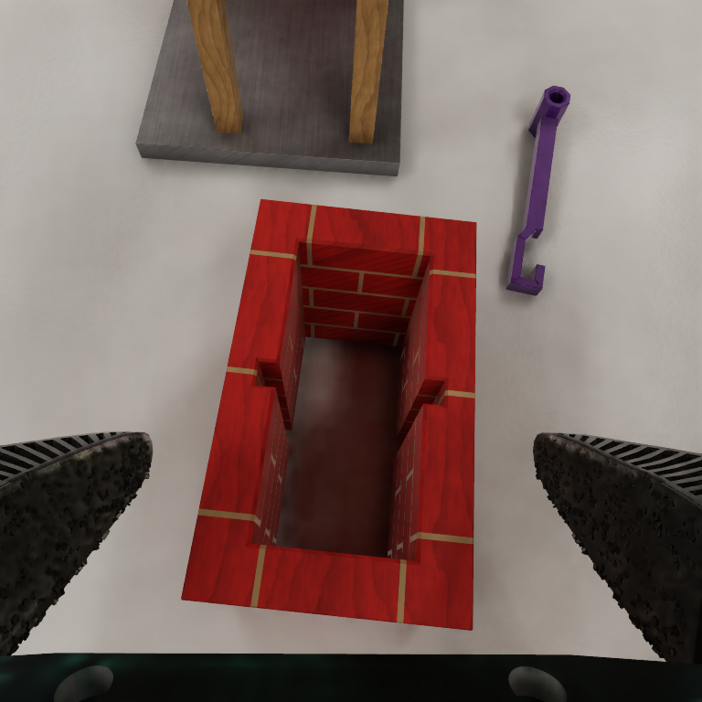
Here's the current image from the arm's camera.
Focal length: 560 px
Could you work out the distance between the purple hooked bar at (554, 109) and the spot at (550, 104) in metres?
It's about 0.003 metres.
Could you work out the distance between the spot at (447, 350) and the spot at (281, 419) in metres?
It's about 0.059 metres.
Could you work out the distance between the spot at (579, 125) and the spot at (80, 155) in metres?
It's about 0.263 metres.
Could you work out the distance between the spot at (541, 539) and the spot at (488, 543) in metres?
It's about 0.021 metres.
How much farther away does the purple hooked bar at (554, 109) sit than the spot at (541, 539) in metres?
Roughly 0.061 metres farther from the camera.
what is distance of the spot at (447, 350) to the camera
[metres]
0.167 metres.
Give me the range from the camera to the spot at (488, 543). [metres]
Looks like 0.219 metres.
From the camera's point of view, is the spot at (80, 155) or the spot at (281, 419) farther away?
the spot at (80, 155)
